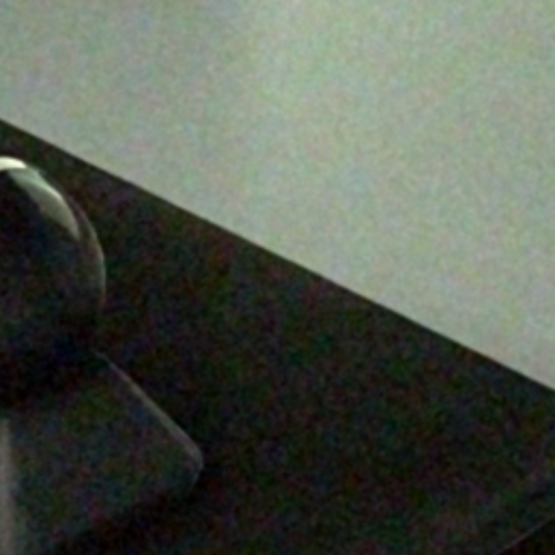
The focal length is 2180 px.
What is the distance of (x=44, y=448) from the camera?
0.81 m

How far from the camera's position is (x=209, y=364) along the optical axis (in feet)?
3.08

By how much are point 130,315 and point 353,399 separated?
0.405ft

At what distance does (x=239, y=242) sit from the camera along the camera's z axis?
102.9cm

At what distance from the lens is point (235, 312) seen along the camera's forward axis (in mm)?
974

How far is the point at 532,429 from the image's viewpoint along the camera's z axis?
0.89 m

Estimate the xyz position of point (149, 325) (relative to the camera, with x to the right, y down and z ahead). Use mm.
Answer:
(-57, 22, 969)

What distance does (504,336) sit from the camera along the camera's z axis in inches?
96.50

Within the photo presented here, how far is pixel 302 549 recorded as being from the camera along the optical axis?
824mm

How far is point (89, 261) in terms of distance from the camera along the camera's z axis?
0.80 m

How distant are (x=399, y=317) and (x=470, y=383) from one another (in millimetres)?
62

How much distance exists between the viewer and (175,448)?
33.02 inches

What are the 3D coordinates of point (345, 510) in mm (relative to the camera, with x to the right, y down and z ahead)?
(26, 90, 844)

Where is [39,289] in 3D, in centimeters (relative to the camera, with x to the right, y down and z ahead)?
(-8.5, 0.4, 78.1)
